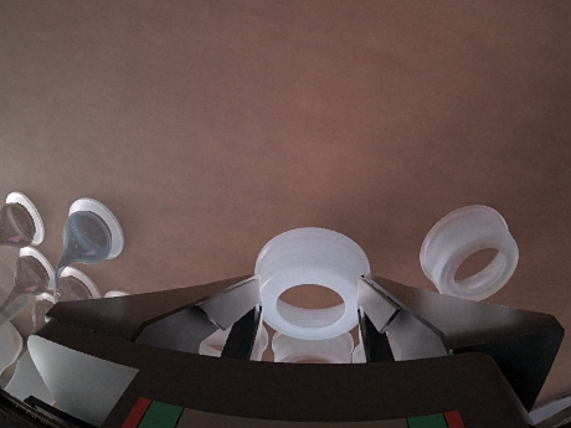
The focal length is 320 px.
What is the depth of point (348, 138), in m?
0.116
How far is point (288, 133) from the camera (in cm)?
11.5
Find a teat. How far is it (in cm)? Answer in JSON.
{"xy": [92, 222], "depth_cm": 11.6}
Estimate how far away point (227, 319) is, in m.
0.069
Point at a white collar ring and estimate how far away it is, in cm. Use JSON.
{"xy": [279, 269], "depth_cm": 9.8}
